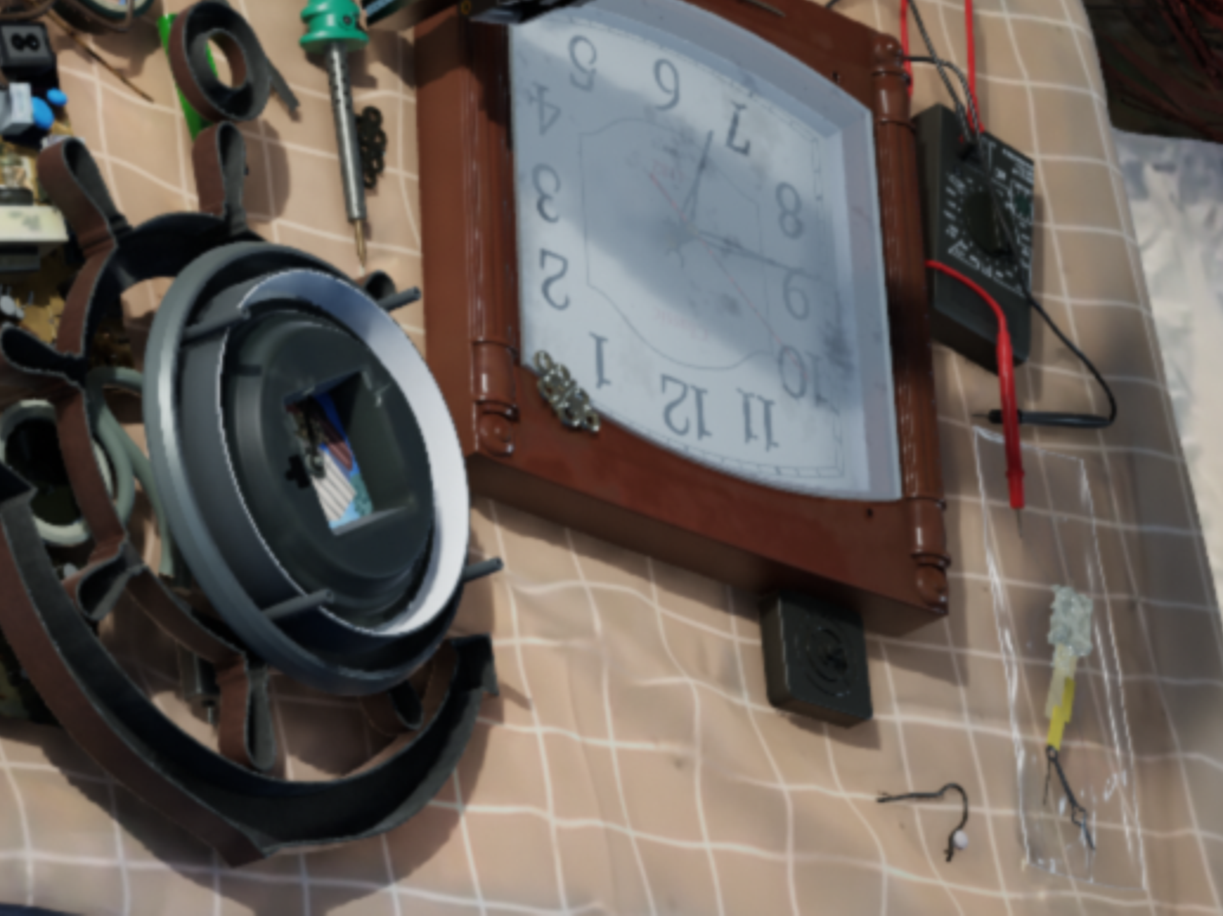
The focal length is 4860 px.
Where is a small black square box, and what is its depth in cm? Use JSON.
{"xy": [796, 673], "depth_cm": 226.8}
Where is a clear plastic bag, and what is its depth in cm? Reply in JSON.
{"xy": [1079, 687], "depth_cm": 239.5}
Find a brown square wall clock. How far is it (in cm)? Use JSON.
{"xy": [741, 185], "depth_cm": 234.6}
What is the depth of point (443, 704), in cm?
211.0
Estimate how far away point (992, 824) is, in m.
2.335
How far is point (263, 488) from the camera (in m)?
2.033
